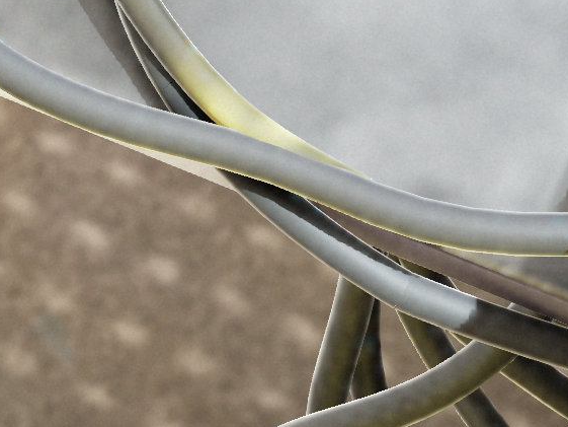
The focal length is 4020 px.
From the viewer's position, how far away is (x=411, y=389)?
64.1cm

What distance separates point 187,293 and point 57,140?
7.3cm

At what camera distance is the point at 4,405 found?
134.7cm

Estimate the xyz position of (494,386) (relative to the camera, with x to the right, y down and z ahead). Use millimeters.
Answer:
(70, 58, 1342)

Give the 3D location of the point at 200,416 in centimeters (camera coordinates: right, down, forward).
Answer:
(-2.8, 6.8, 134.3)

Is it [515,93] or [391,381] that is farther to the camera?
[391,381]

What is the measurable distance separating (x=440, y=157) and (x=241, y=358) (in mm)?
767

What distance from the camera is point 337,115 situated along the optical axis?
1.932ft

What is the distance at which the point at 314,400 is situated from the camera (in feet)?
2.259

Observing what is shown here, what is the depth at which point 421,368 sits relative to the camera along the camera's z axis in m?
1.345

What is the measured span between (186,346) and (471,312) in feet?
2.537

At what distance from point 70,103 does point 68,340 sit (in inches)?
30.60

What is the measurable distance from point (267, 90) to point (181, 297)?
30.32 inches

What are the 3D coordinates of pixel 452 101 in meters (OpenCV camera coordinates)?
(0.025, -0.016, 0.589)

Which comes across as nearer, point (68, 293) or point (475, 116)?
point (475, 116)

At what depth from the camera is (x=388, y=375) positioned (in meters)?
1.345

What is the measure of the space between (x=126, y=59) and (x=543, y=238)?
0.234ft

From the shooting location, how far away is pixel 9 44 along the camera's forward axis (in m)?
0.596

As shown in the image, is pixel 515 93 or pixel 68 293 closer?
pixel 515 93

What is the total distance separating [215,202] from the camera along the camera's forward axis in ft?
4.498

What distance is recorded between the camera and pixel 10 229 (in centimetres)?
137.1
